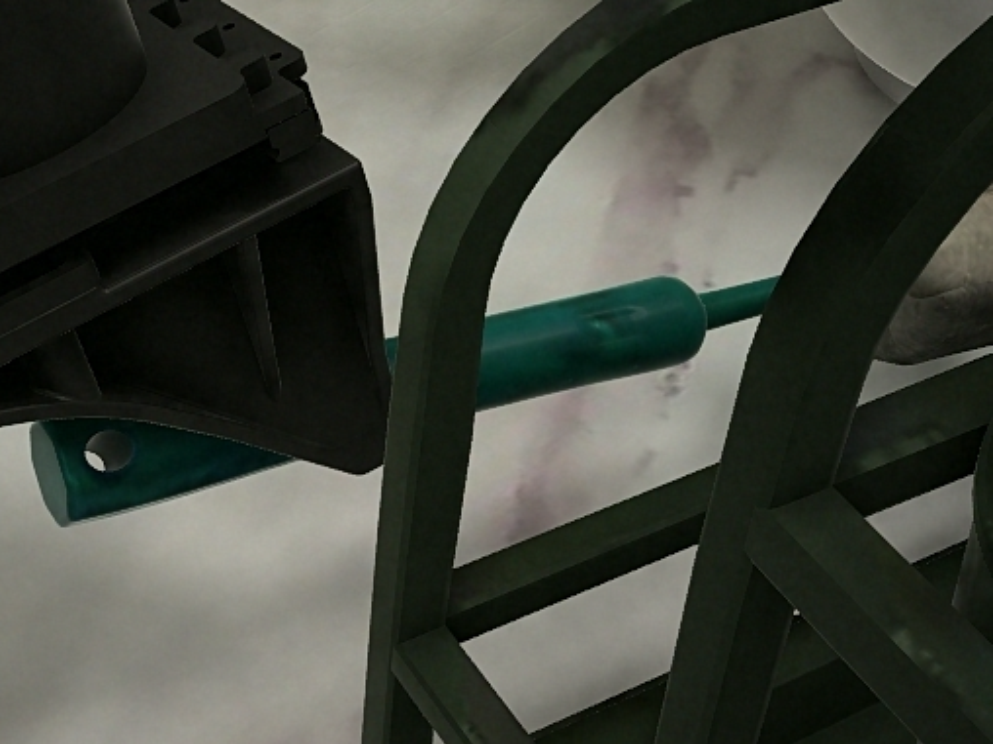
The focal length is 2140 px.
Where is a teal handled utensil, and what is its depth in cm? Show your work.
Location: (606, 325)
Edges: (614, 287), (634, 374)
Span in pixels = √((634 - 614)² + (374 - 287)²) = 89 px
True span ≈ 2.0 cm
Depth = focal length · true span / span in pixels = 2140 · 2.0 / 89 = 48.1 cm
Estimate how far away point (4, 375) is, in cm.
38.2
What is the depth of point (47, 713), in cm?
47.7
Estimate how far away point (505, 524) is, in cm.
52.2
